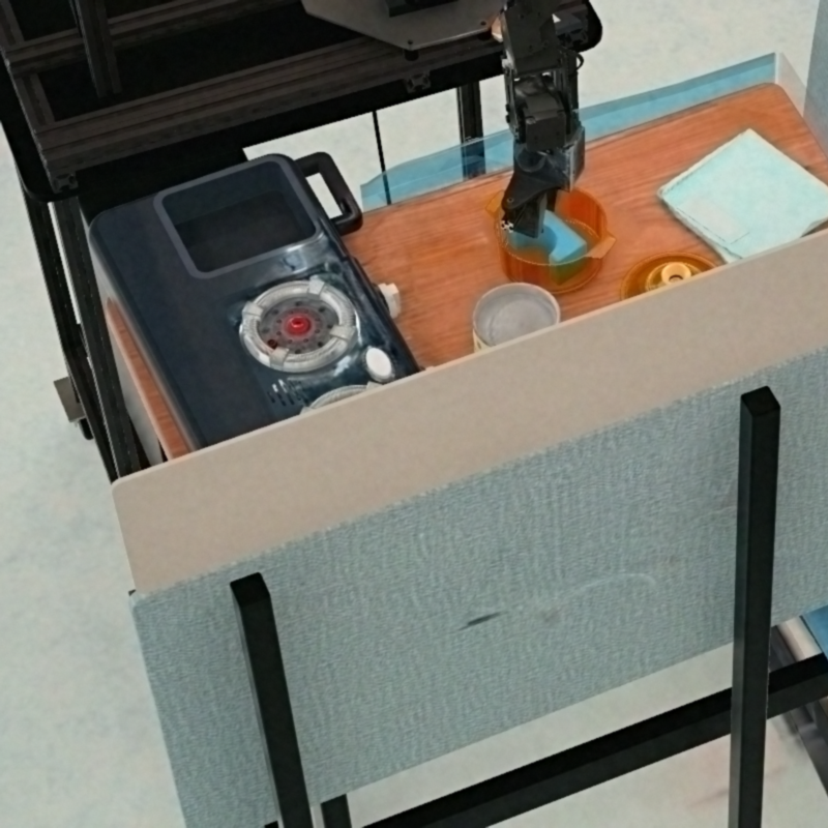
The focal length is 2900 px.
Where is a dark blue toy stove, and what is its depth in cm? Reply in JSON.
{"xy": [203, 306], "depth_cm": 221.5}
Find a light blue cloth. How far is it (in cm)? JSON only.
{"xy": [741, 180], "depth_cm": 234.5}
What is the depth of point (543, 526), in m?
1.99
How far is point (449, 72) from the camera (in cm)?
241.4
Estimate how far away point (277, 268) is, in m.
2.24
